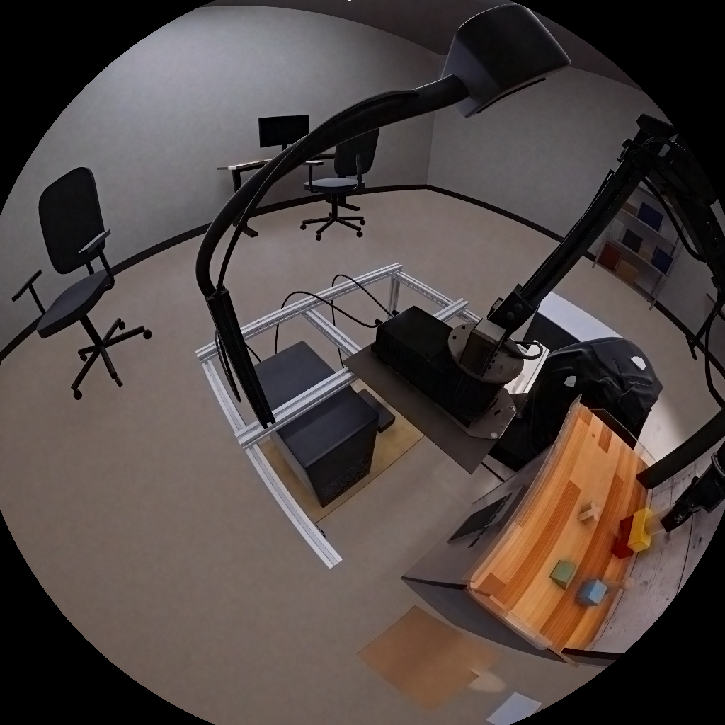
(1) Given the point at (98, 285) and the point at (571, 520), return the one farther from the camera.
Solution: The point at (98, 285).
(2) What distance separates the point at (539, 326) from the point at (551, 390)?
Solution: About 19.7 centimeters.
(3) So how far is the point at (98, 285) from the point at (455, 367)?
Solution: About 152.6 centimeters.
